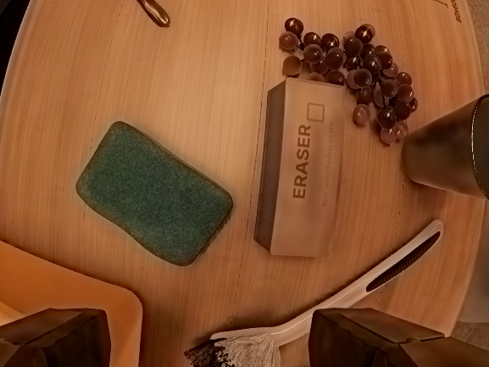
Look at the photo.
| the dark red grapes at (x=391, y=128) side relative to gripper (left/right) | right |
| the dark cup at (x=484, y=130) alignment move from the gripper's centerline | right by 22.5 centimetres and up by 8.4 centimetres |
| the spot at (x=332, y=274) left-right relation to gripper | right |
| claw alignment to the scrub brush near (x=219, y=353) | right by 0.7 centimetres and down by 8.8 centimetres |
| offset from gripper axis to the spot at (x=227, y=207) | right by 1.3 centimetres and up by 2.8 centimetres |
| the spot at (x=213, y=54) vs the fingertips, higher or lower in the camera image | higher |
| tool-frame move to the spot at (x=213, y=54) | right by 0.4 centimetres, up by 15.6 centimetres and forward by 13.9 centimetres |
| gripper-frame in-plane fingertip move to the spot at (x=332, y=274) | right by 11.0 centimetres and down by 3.9 centimetres |
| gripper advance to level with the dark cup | 5.4 centimetres |
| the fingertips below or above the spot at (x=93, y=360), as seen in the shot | above |
